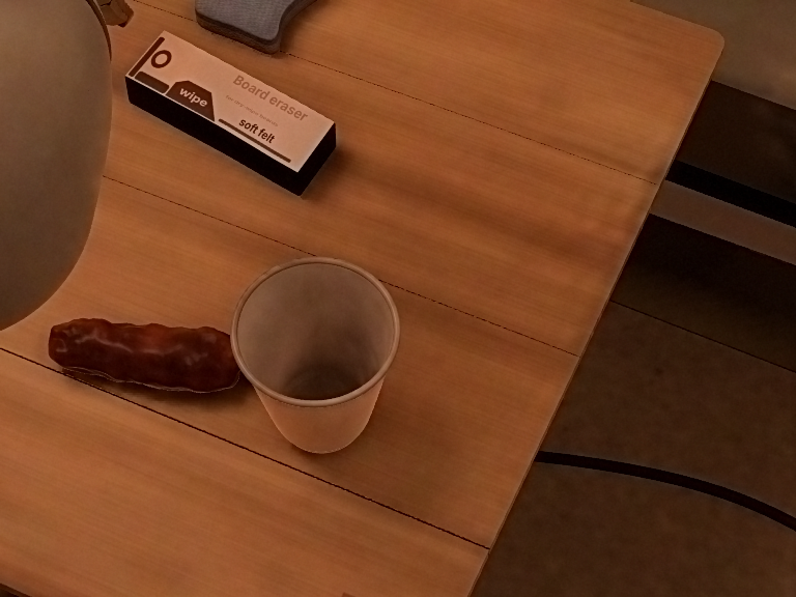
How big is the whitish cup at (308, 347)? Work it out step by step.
Physical span ≈ 11.6 cm
Endpoints: (275, 425), (345, 261)
Span in the image = √((345 - 275)² + (425 - 261)²) = 178 px
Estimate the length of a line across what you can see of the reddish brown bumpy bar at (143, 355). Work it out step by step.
Physical span ≈ 4.2 cm
Endpoints: (142, 383), (146, 324)
Span in the image = √((146 - 142)² + (383 - 324)²) = 59 px
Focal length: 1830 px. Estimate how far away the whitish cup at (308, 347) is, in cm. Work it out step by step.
Depth = focal length × physical span / span in the image = 1830 × 11.6 / 178 = 119.3 cm
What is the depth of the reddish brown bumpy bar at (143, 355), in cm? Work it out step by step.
Depth = focal length × physical span / span in the image = 1830 × 4.2 / 59 = 130.3 cm
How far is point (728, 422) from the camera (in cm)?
173.8
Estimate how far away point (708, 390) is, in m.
1.75
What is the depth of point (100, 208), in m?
1.32
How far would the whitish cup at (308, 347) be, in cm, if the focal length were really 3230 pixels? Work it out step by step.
Depth = focal length × physical span / span in the image = 3230 × 11.6 / 178 = 210.5 cm
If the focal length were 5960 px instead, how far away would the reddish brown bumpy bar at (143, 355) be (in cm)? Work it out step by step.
Depth = focal length × physical span / span in the image = 5960 × 4.2 / 59 = 424.3 cm
